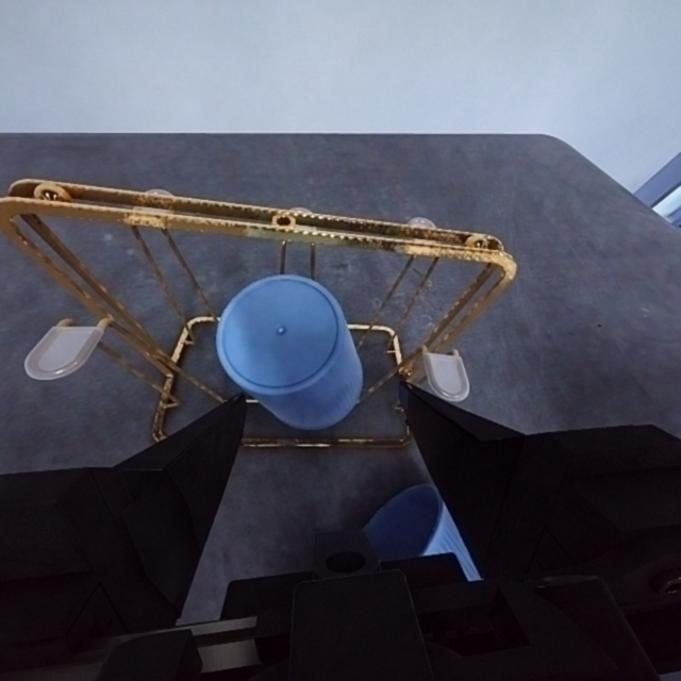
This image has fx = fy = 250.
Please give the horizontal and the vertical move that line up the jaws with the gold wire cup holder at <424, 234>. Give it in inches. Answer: I'd say 2.0 inches right and 3.0 inches up.
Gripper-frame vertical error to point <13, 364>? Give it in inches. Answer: You'd move 1.2 inches down.
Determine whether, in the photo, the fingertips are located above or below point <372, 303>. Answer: In the photo, the fingertips are below point <372, 303>.
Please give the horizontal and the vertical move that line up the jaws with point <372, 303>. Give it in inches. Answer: I'd say 2.7 inches right and 0.2 inches up.
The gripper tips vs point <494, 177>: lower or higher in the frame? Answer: In the frame, the gripper tips appear lower than point <494, 177>.
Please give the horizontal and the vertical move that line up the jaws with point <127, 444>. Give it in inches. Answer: I'd say 6.4 inches left and 3.3 inches down.
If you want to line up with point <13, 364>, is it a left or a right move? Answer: Left!
